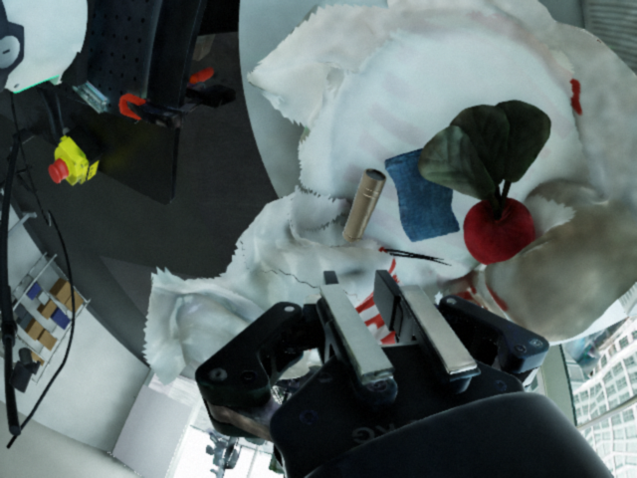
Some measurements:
the small torch at (359, 224) distance from viewpoint (centimetres):
32.1
the stop switch at (73, 159) distance from viewpoint (centimetres):
30.5
the spot at (157, 278) distance from viewpoint (centimetres):
20.7
the spot at (555, 157) distance from viewpoint (centimetres):
22.4
the spot at (322, 391) distance from viewpoint (centimetres):
7.3
the spot at (332, 39) distance from viewpoint (centimetres):
15.2
distance from camera to the spot at (435, 242) (centimetres):
34.5
